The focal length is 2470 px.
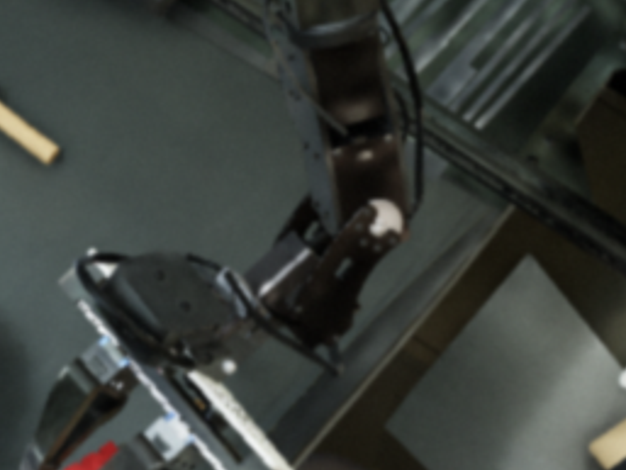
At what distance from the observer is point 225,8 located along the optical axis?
1.499 meters

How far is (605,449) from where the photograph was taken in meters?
1.510

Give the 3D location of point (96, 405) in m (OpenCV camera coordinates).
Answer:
(-0.111, 0.087, 1.260)

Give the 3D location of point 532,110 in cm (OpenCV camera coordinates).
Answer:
(13.3, -7.5, 149.4)

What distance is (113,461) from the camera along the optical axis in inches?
47.91

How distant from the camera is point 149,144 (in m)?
1.452

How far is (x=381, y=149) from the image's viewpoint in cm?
120.6

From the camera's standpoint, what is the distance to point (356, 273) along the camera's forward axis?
122.0 cm

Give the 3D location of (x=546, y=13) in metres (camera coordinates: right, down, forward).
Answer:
(0.145, -0.138, 1.530)

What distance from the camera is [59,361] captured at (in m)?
1.378

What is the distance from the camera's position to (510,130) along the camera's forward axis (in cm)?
148.6

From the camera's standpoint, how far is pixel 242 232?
1.431 meters
